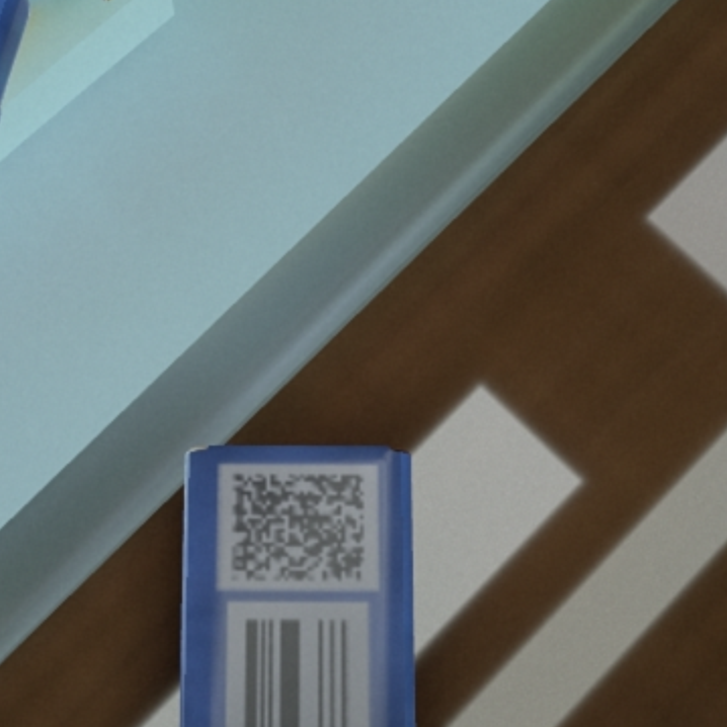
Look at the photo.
From the look of it, the point at (355, 665) is eleven centimetres from the camera.
The camera's distance to the blue lighter located at (327, 717) comes out to eleven centimetres.
The point at (345, 649) and the point at (241, 691) sit about one centimetre from each other.
From the look of it, the point at (345, 649) is eleven centimetres from the camera.
The distance between the lens and the point at (215, 549) is eleven centimetres.
The segment joining the point at (355, 665) and the point at (254, 717) has a length of one centimetre.
